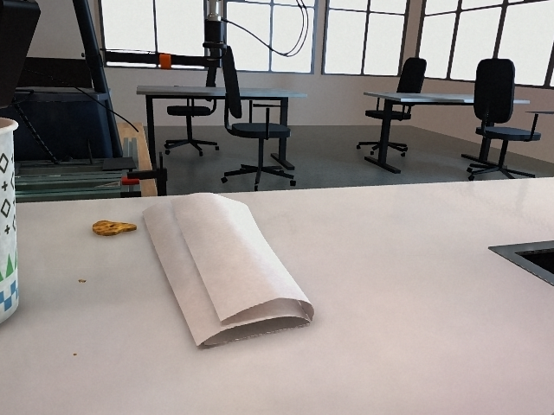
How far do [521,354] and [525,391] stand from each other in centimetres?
3.2

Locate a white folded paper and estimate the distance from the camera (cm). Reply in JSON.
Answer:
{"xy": [225, 252], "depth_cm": 31.2}

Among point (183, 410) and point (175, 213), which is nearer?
point (183, 410)

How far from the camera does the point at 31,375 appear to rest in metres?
0.216

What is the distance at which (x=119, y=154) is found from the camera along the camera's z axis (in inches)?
40.98

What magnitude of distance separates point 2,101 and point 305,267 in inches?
8.91

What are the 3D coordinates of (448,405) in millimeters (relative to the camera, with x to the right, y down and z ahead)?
(83, 96, 207)

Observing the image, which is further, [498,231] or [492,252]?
[498,231]

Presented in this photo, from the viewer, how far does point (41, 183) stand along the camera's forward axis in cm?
80.2

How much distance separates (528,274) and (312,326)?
7.75 inches

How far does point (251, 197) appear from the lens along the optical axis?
0.507 meters

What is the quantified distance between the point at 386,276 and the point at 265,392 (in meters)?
0.155

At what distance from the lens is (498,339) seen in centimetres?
25.9

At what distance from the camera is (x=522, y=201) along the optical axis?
1.756 feet

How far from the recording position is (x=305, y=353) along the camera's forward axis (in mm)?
240

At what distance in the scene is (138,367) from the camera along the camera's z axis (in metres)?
0.225

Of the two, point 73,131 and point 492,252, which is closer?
point 492,252

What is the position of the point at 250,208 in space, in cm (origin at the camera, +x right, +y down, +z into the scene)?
(-2.9, 0.1, 46.9)
